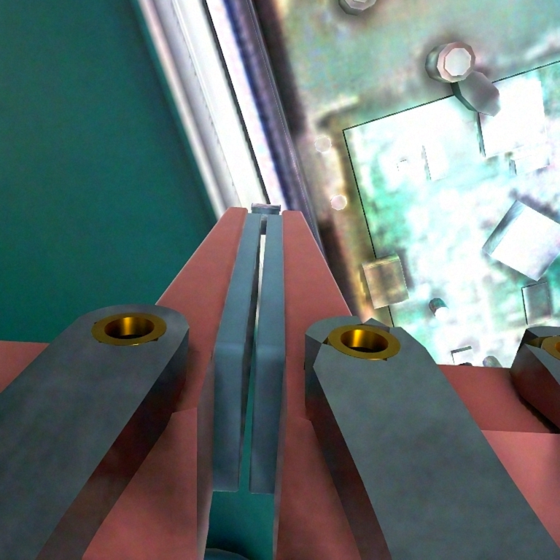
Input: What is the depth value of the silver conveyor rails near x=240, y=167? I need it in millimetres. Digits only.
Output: 151
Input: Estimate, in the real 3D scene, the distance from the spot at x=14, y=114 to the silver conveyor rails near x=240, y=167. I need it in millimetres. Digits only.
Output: 69
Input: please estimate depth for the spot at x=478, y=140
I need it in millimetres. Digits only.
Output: 154
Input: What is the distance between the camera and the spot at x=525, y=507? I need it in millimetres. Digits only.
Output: 26
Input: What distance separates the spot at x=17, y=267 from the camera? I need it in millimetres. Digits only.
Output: 168
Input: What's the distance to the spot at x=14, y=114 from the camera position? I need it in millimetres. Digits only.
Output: 150
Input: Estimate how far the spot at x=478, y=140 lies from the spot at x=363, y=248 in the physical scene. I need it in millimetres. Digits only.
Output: 48
